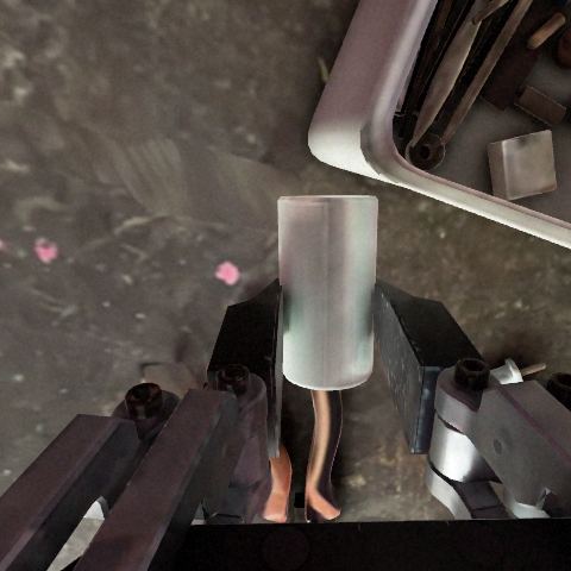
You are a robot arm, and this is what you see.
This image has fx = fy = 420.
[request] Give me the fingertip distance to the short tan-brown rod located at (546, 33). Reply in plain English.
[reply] Distance from the claw tips to the short tan-brown rod located at (546, 33) is estimated at 7.2 inches.
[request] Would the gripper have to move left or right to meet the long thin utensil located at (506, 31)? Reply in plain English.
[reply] The long thin utensil located at (506, 31) is positioned to the gripper's right.
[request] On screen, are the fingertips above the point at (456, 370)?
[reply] Yes.
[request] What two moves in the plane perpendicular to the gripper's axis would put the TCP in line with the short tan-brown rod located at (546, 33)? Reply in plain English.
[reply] To line the gripper up with the short tan-brown rod located at (546, 33) in its own frame, it should move 4.5 inches to the right and 3.3 inches up.
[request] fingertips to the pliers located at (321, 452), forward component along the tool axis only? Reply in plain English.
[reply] Only counting the approach direction, the pliers located at (321, 452) are forward of the fingertip plane by 3.0 inches.
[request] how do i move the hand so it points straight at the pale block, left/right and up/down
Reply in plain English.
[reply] In the plane at right angles to the fingers, the tool must move to align with the pale block by 4.0 inches to the right and 1.0 inches up.
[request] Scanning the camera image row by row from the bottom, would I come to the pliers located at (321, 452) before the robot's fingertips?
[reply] Yes.
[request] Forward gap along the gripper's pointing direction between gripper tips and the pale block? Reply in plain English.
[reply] The fingertips would draw level with the pale block after a forward move of 3.8 inches.
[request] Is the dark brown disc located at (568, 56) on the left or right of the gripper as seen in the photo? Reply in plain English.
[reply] Aligning the TCP with the dark brown disc located at (568, 56) requires a shift to the right.
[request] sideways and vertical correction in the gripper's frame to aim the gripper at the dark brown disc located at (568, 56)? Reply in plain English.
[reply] The in-plane displacement from the gripper axis to the dark brown disc located at (568, 56) amounts to 5.0 inches to the right and 2.9 inches up.
